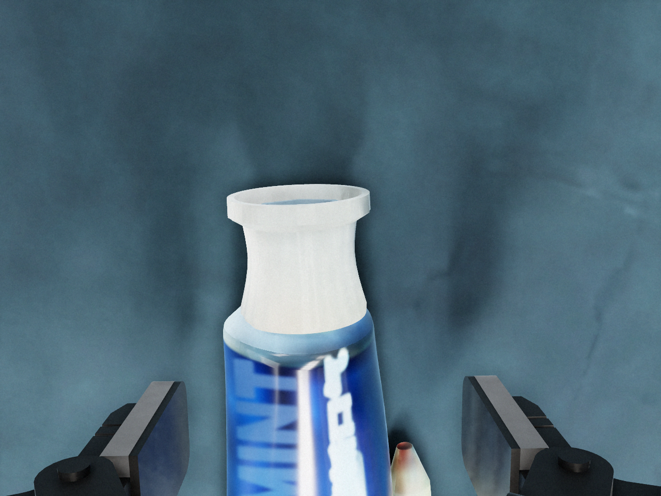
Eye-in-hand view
<question>distance camera the point at (182,198)
Answer in a sentence.</question>
<answer>Along the camera's viewing axis, the point at (182,198) is 163 mm out.</answer>
<question>the point at (344,407) further from lens than the point at (610,348)
Write 1 for yes and 0 for no.</question>
<answer>0</answer>
<question>What's the camera's distance to the point at (230,427)? Answer in a sentence.</question>
<answer>The scene depth at the point at (230,427) is 149 mm.</answer>
<question>Depth estimate for the point at (193,433), please. Answer in a sentence.</question>
<answer>The point at (193,433) is at a depth of 175 mm.</answer>
<question>What's the z-distance of the point at (153,119) from the camera? Answer in a sentence.</question>
<answer>The range from the camera to the point at (153,119) is 160 mm.</answer>
<question>Judging from the image, how far is the point at (344,407) from the point at (230,427)? Answer in a sentence.</question>
<answer>From the point at (344,407) to the point at (230,427) it is 28 mm.</answer>
<question>So how far away from us is the point at (4,248) in this picture? Answer in a sentence.</question>
<answer>In this image, the depth of the point at (4,248) is roughly 165 mm.</answer>
